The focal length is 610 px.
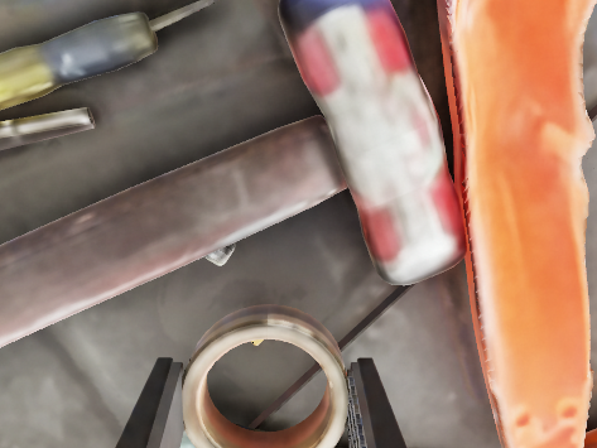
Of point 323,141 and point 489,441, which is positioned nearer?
point 323,141

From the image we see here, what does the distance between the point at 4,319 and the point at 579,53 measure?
7.39 inches

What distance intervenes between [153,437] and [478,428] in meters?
0.142

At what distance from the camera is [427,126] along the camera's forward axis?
177 mm

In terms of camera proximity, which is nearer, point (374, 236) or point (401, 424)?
point (374, 236)

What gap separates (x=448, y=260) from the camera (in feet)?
0.629

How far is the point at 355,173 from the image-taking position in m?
0.180

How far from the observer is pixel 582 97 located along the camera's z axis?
179 mm

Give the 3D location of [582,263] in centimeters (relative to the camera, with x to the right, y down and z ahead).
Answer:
(8.8, 1.2, 19.1)

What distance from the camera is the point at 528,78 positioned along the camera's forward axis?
0.186 m

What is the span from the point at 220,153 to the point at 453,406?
13.1 centimetres

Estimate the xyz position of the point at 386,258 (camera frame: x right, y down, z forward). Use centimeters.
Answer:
(2.8, 1.1, 19.0)

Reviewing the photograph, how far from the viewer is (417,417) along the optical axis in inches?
9.12

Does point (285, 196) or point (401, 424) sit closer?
point (285, 196)

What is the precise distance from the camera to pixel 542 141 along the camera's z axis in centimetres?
19.1

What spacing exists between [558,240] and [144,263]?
0.129m

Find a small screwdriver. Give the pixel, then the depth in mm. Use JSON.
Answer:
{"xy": [54, 59], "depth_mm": 186}

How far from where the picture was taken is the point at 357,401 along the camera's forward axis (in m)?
0.157
